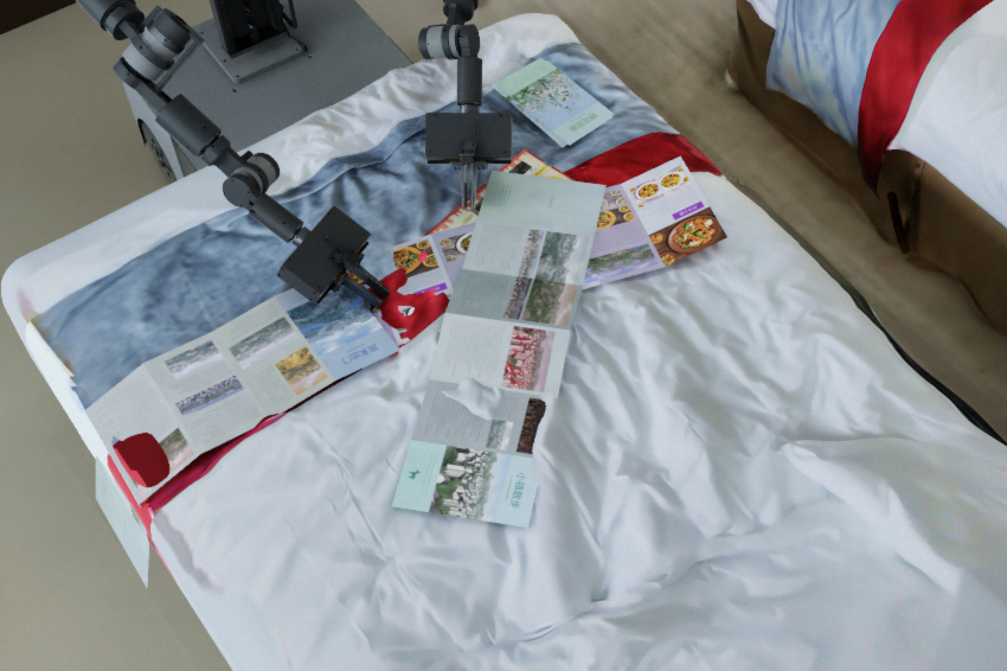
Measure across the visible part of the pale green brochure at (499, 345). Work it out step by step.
Real size ≈ 22.0 cm
Endpoints: (440, 332), (564, 361)
Apparent size = √((564 − 440)² + (361 − 332)²) = 127 px
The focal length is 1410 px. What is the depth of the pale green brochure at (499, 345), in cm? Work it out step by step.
Distance = focal length × real size / apparent size = 1410 × 22.0 / 127 = 244.3 cm
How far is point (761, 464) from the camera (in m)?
2.29
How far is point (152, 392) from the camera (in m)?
2.35
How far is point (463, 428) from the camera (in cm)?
231.4
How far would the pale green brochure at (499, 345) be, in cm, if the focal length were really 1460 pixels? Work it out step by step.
Distance = focal length × real size / apparent size = 1460 × 22.0 / 127 = 252.9 cm
